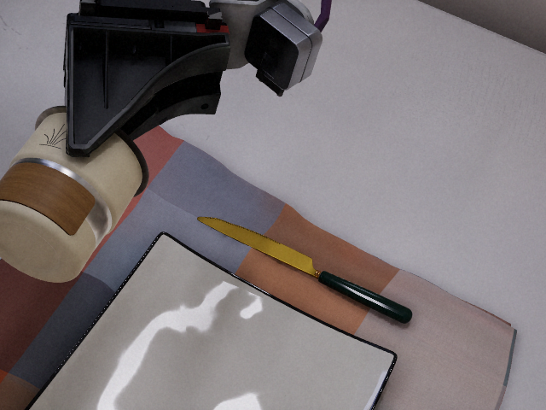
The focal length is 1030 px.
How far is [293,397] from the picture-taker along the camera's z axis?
0.779 m

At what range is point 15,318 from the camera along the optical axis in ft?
2.591

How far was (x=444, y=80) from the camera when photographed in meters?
1.031

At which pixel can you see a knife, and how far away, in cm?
(299,258), 86.2 cm

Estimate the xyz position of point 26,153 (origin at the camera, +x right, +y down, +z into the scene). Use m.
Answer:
(-0.144, -0.030, 0.600)

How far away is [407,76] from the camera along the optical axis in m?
1.026

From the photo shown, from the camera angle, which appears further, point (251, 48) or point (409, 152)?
point (409, 152)

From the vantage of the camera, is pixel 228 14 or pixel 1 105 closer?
pixel 228 14

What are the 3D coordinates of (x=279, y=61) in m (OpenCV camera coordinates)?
(0.004, -0.092, 0.659)

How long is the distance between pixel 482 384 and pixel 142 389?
0.272 metres

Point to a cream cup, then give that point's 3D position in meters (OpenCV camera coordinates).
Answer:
(63, 225), at (-0.118, 0.011, 0.575)

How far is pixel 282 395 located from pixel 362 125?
30.5 cm

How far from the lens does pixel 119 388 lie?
760 millimetres

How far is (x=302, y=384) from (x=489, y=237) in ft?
0.793

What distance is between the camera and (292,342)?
2.642ft

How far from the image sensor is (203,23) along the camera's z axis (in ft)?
2.120

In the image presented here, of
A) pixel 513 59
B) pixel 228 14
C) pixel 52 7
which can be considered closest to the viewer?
pixel 228 14

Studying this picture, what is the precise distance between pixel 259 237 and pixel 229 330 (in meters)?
0.100

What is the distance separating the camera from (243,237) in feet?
2.843
